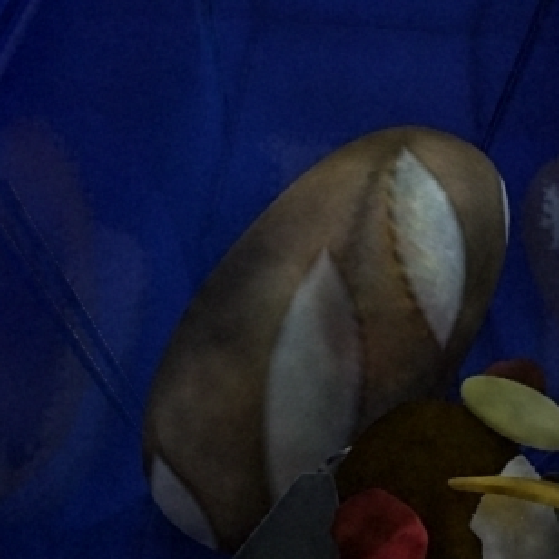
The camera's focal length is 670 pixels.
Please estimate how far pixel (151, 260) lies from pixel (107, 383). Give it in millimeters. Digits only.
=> 39
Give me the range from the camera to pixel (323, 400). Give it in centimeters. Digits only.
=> 13.3
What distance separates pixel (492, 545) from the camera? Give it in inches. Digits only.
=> 2.7
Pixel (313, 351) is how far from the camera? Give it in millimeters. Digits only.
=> 138
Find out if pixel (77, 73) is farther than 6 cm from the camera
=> Yes.
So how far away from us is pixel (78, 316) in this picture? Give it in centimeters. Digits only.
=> 13.3
